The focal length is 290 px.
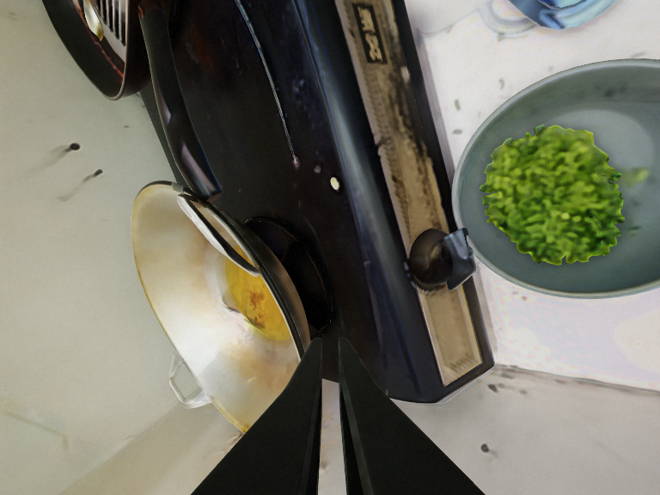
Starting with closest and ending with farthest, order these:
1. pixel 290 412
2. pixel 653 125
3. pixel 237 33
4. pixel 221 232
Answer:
1. pixel 290 412
2. pixel 653 125
3. pixel 237 33
4. pixel 221 232

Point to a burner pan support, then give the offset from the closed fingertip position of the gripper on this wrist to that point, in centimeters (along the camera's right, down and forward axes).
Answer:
(312, 318), offset (-2.1, 4.5, 23.5)

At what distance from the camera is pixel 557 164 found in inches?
9.74

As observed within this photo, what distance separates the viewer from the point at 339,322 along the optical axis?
1.115 ft

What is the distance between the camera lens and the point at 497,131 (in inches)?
9.77

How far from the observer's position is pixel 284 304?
206mm

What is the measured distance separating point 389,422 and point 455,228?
0.27 m

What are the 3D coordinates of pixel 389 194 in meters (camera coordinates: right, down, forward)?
(0.053, -0.047, 0.263)

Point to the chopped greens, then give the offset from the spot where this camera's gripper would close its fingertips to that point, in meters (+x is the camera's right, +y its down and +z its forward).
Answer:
[574,192], offset (0.200, -0.084, 0.132)

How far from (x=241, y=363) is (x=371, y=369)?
0.594 ft

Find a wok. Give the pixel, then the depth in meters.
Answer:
(204, 257), 0.384 meters

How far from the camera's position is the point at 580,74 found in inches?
7.54

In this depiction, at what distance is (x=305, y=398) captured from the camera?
0.222 feet

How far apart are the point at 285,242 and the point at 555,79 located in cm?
27.4

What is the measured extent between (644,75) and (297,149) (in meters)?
0.25

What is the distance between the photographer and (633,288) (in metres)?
0.20

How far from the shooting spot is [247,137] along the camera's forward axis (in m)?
0.33

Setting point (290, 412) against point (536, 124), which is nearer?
point (290, 412)

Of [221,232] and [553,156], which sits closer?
[553,156]

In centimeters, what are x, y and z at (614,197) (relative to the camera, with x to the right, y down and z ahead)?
(22.8, -4.0, 23.6)
